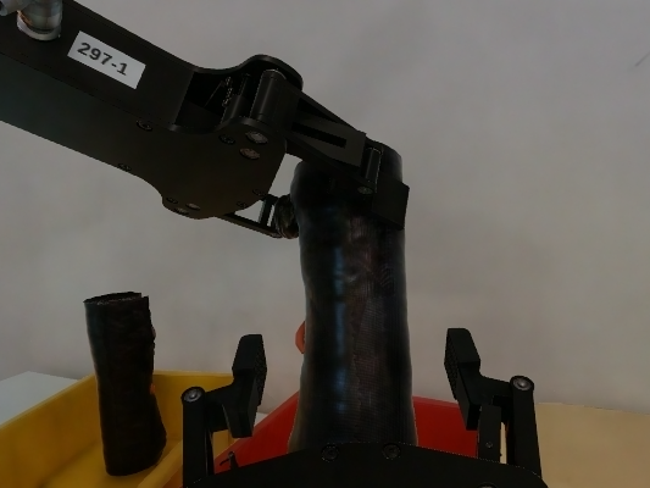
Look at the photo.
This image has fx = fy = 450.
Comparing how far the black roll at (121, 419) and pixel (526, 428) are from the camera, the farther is the black roll at (121, 419).
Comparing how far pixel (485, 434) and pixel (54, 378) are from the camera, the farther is pixel (54, 378).
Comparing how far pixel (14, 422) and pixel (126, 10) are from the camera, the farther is pixel (126, 10).
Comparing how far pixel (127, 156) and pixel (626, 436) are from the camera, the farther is pixel (626, 436).
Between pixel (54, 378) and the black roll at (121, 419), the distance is 35.3 centimeters.
